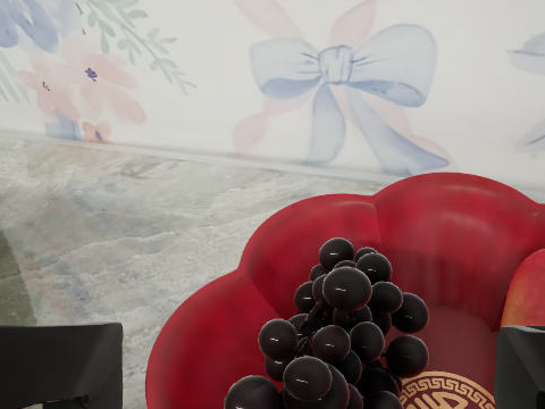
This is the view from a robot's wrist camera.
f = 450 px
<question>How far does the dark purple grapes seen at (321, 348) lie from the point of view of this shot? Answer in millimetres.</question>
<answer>157</answer>
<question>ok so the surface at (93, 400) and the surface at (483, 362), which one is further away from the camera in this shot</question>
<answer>surface at (483, 362)</answer>
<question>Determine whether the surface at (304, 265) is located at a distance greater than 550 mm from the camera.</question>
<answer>No.</answer>
